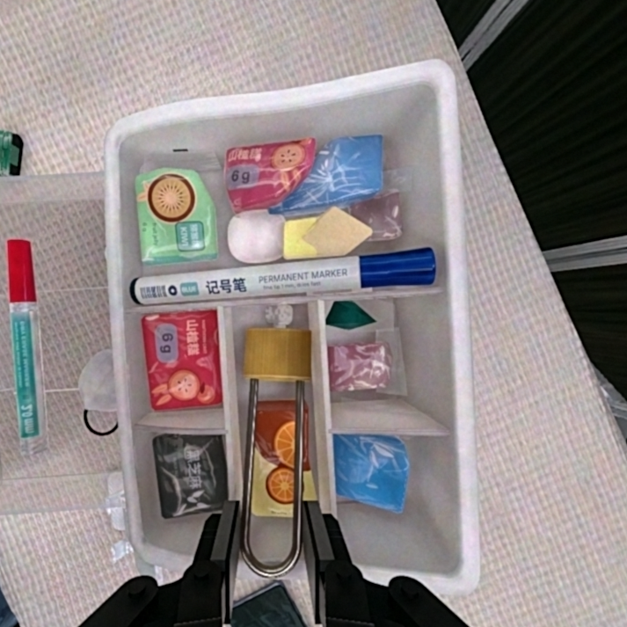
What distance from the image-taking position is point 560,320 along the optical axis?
0.42 m

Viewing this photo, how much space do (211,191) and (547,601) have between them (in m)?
0.56

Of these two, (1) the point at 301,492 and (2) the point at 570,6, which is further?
(2) the point at 570,6

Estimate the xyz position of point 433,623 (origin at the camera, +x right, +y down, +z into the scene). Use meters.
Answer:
(0.030, 0.082, 0.093)

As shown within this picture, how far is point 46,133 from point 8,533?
0.46m

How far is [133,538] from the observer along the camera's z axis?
14.9 cm

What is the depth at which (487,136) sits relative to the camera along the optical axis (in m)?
0.40

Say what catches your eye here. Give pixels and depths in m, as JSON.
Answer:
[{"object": "yellow brass padlock", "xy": [274, 357], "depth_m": 0.163}, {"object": "blue sachet", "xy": [333, 175], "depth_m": 0.163}, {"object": "green candy packet", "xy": [168, 179], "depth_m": 0.152}]

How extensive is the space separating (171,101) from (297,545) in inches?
16.56

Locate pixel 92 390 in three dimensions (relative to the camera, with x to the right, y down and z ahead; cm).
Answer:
(-14.3, 4.9, 19.1)

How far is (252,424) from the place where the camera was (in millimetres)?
156

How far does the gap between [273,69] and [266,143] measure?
28.0 centimetres

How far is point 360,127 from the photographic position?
16.3 centimetres

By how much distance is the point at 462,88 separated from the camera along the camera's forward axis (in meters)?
0.40

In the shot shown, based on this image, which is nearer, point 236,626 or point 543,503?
point 236,626

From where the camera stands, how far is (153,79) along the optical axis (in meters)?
0.34

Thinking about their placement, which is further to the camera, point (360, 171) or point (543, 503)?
point (543, 503)

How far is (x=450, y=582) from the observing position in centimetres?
14.2
